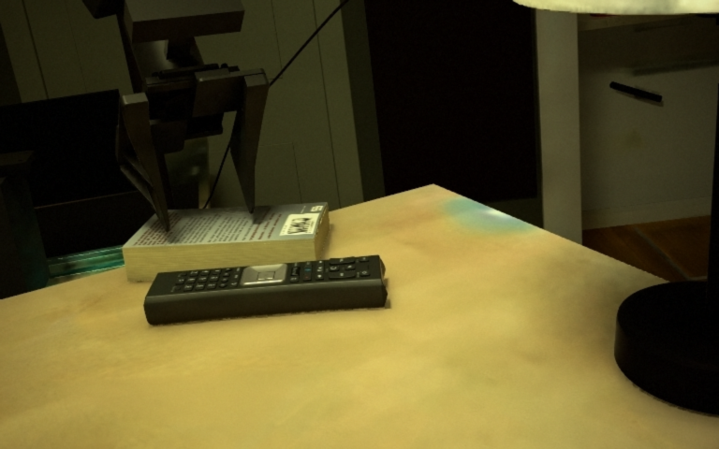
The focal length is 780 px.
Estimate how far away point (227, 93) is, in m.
0.671
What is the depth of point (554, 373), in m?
0.505
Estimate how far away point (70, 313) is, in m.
0.645
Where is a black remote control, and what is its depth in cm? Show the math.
Position in the image: (295, 293)
Edge pixels: (145, 299), (383, 280)
Size in pixels = sqrt((383 - 145)^2 + (299 - 280)^2) = 239 px
True size: about 18.5 cm
Depth = focal length * true size / size in pixels = 780 * 18.5 / 239 = 60.4 cm
